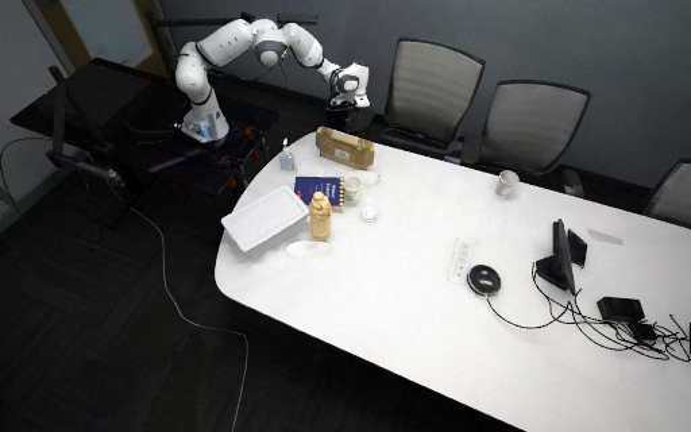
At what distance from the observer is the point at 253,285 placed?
5.085 ft

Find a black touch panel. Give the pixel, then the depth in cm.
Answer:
[549,267], 160.7 cm

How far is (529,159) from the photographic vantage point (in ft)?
7.661

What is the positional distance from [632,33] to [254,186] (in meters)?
2.261

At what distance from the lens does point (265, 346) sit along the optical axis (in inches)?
83.84

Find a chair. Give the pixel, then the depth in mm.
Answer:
[529,116], 2172 mm

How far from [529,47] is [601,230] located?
127.5 centimetres

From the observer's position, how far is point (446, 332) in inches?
57.58

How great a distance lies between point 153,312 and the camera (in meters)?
2.221

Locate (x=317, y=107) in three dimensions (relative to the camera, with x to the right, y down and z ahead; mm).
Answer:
(-247, -972, 3379)

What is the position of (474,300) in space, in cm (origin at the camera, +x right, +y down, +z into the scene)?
(52.8, 34.5, 154.6)

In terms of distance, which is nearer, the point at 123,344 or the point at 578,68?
the point at 123,344

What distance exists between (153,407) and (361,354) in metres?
1.255

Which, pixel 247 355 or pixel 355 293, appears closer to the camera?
pixel 355 293

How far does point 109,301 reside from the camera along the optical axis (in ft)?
7.382

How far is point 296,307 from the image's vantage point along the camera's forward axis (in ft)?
4.928

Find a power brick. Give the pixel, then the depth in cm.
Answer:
(621, 315), 146.7 cm

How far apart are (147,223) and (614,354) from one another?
8.804ft

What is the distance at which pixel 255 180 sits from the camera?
1.884 metres

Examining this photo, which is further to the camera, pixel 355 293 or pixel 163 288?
pixel 163 288

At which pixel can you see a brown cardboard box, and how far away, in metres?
(363, 155), 1.846 metres

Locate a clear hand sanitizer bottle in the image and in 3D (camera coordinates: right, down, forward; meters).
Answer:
(290, 166), at (-0.275, -0.247, 1.897)
